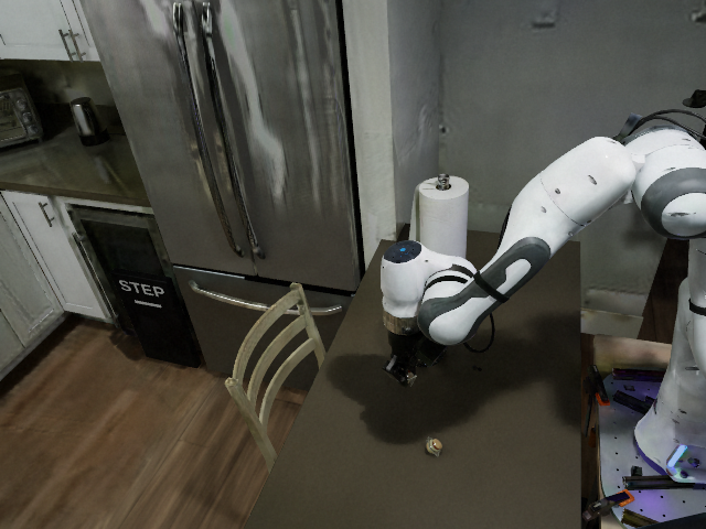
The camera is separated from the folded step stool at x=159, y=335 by 2.65 m.
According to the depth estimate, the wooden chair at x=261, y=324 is 1.59 m from the camera.
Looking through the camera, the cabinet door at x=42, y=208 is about 2.42 m away.
